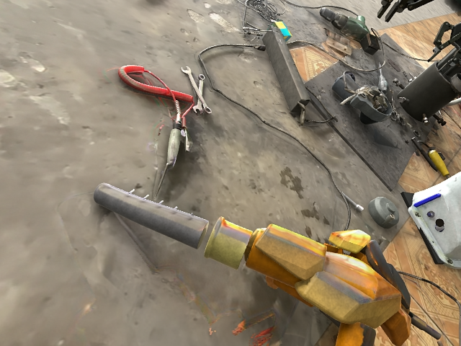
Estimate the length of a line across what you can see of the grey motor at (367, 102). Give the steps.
True size: about 18.3 cm
Endpoints: (337, 78), (386, 118)
Apparent size = sqrt((386 - 337)^2 + (118 - 78)^2) = 63 px
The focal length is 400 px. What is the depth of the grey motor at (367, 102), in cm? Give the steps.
Distance = focal length * true size / apparent size = 400 * 18.3 / 63 = 116.2 cm
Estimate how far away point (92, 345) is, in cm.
50.7
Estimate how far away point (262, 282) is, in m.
0.687
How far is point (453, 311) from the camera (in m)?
0.906
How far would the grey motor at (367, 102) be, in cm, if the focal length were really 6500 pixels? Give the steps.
Distance = focal length * true size / apparent size = 6500 * 18.3 / 63 = 1888.1 cm
